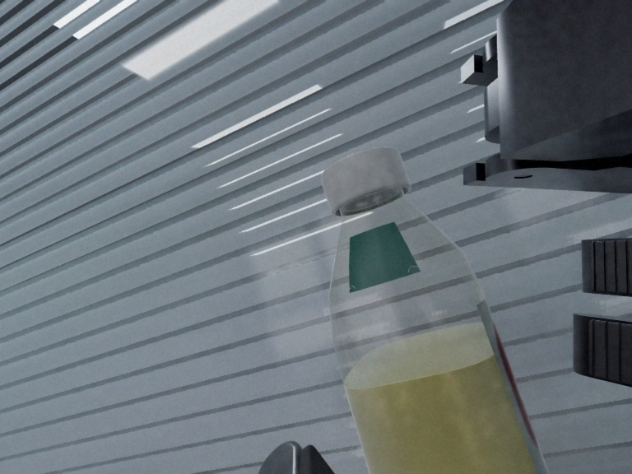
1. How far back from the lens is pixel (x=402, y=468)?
About 10.3 cm from the camera.
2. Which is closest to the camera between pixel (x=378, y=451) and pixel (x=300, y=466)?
It looks like pixel (x=300, y=466) is nearer.
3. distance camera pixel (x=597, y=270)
12.3 cm, roughly.
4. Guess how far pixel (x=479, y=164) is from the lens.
Roughly 6.0 cm.
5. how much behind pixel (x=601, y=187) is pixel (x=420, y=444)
Roughly 3.7 cm farther from the camera.
